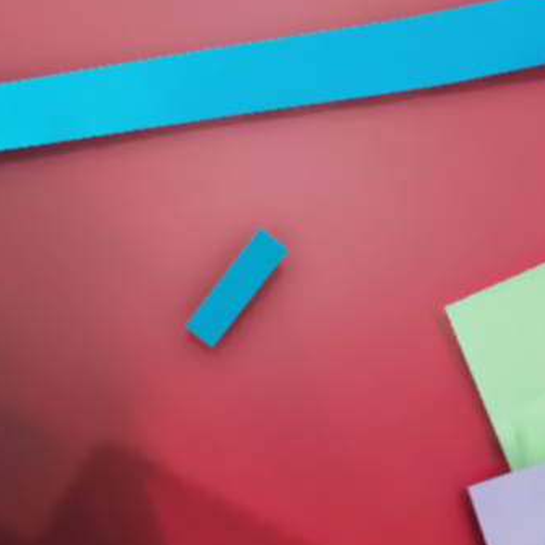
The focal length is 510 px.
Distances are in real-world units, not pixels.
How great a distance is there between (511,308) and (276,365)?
0.238 ft

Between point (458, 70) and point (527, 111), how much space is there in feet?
0.084

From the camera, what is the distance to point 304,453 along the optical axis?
0.487 ft

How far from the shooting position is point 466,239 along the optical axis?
0.529 feet

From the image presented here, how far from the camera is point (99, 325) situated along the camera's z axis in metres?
0.150

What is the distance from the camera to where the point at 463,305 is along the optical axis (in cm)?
15.6

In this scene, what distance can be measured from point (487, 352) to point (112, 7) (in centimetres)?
15.2

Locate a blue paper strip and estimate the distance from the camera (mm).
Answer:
(250, 83), 160 mm

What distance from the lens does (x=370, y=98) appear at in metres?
0.165

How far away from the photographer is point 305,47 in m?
0.163

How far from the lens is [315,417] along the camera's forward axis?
0.150m

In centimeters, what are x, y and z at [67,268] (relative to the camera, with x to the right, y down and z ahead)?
(-6.1, 0.0, 15.2)

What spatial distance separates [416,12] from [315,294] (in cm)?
9.0

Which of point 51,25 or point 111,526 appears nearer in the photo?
point 111,526

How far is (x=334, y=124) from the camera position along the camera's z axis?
163 mm

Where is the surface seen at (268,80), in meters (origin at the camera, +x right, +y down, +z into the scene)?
(-0.002, -0.055, 0.160)
